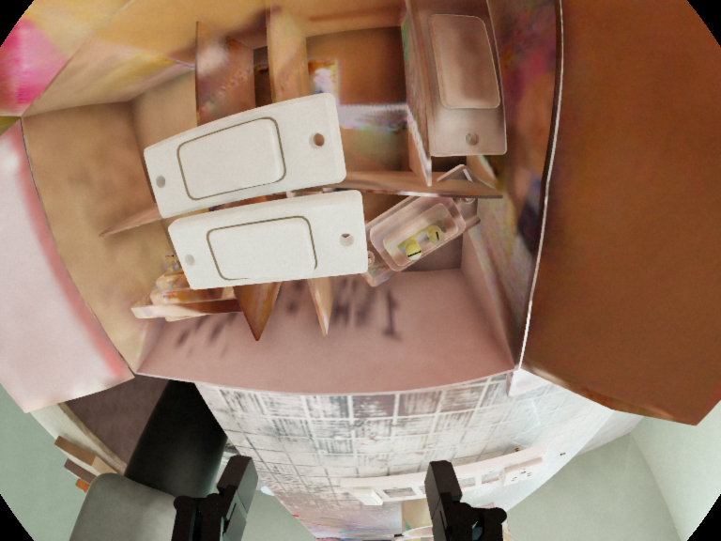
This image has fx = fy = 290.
### Estimate the distance between the camera and the socket module @ (525, 469). Report lengths in centimetres.
roughly 22.1 centimetres

### Estimate the distance between the camera and the white switch module @ (268, 249). Report lengths in centimetres.
roughly 7.3 centimetres

### Estimate the distance between the camera and the spot at pixel (71, 336). Report lengths in centimetres.
roughly 7.2 centimetres

### Estimate the distance between the camera and the spot at pixel (422, 471). Report lengths in centimetres.
roughly 26.7 centimetres

### Estimate the distance between the camera and the spot at pixel (394, 285). Report lengths in centimetres.
roughly 13.1 centimetres

### Estimate the distance between the camera and the spot at pixel (346, 87). Report lengths in centimetres.
roughly 9.9 centimetres

### Could you tell me how far apart the socket module @ (525, 469) and the white switch module @ (268, 249) really are, in centimetres?
roughly 32.5 centimetres

### Could you estimate how far the spot at pixel (109, 131) is from the camera, in centimetres?
roughly 8.4 centimetres

